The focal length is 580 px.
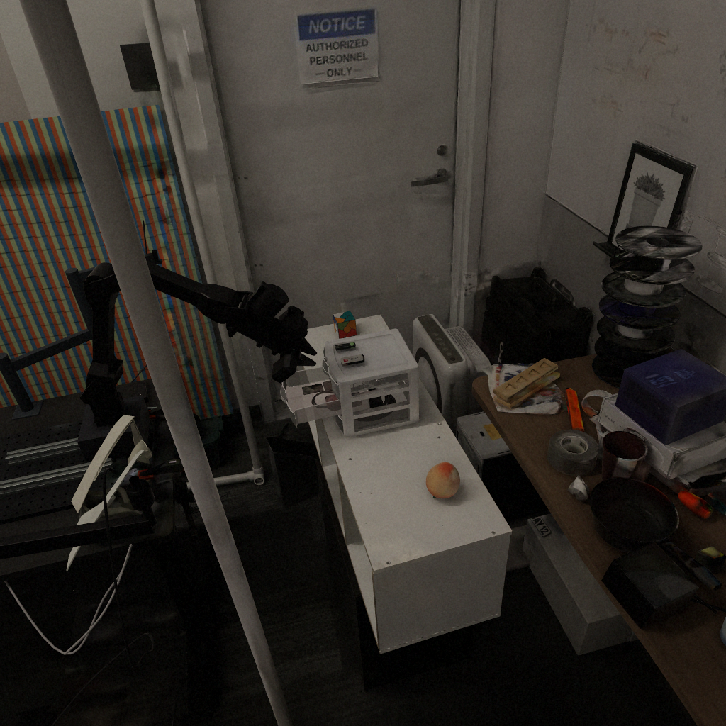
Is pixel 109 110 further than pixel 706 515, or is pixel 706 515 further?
pixel 109 110

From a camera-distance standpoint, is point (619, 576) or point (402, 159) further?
point (402, 159)

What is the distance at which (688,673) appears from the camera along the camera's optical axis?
1011 millimetres

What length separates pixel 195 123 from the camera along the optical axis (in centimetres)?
193.1

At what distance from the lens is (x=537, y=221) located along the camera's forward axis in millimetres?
2443

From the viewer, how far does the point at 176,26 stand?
5.801 ft

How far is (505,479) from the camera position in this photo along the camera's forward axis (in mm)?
2004

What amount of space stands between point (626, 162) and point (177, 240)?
1.53 meters

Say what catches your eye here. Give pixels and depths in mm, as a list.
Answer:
- filament spool [664,258]: 1394 mm
- purple box [688,392]: 1231 mm
- black box [667,588]: 1063 mm
- black frying pan [650,512]: 1281 mm
- gray duct tape roll [556,459]: 1392 mm

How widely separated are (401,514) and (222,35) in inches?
64.92

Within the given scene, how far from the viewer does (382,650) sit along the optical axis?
1.30 m

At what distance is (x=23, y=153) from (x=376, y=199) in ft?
4.07

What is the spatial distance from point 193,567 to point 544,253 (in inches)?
72.86

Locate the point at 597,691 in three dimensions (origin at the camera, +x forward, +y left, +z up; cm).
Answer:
(166.8, -67.2, -94.2)

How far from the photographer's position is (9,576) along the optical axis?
1193 mm

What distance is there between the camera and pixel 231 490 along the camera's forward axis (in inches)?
93.35

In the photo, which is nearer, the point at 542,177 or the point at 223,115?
the point at 223,115

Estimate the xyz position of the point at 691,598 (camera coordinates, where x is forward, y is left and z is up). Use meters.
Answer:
(1.116, -0.631, -0.452)
